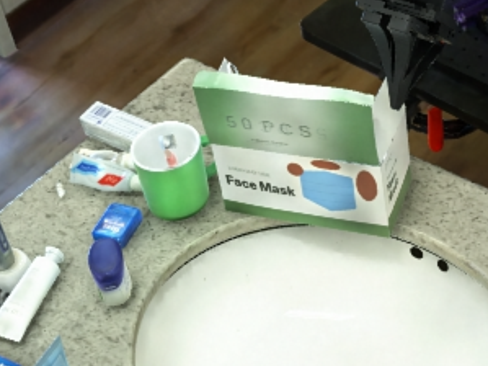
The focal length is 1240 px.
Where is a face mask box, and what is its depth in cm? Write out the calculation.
Position in the image: (288, 178)
Endpoints: (207, 137), (409, 160)
Apparent size = sqrt((409 - 207)**2 + (160 - 137)**2) = 203 px
True size ~ 21.8 cm
Distance from the camera = focal length * true size / apparent size = 1240 * 21.8 / 203 = 133.2 cm
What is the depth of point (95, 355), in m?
1.245
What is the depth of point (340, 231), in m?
1.376
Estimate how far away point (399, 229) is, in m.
1.326
